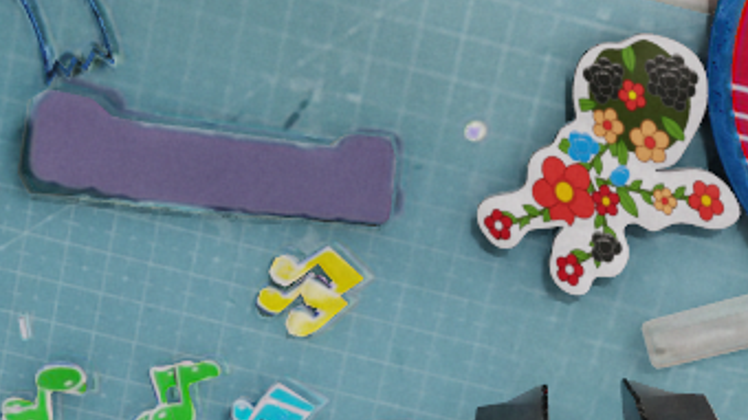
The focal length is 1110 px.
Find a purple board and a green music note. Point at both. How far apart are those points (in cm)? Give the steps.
Purple board: pixel (366, 163), depth ≈ 25.7 cm
Green music note: pixel (62, 379), depth ≈ 26.6 cm
Offset across the image ≈ 9.0 cm
Depth offset = 26.6 − 25.7 = 0.9 cm
Straight-line distance = √(offset across the image² + depth offset²) = √(9.0² + 0.9²) = 9.0 cm
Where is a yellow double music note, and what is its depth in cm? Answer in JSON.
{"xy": [326, 256], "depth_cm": 26.2}
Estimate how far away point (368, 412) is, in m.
0.272
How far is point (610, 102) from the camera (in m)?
0.253
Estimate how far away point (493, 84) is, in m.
0.258
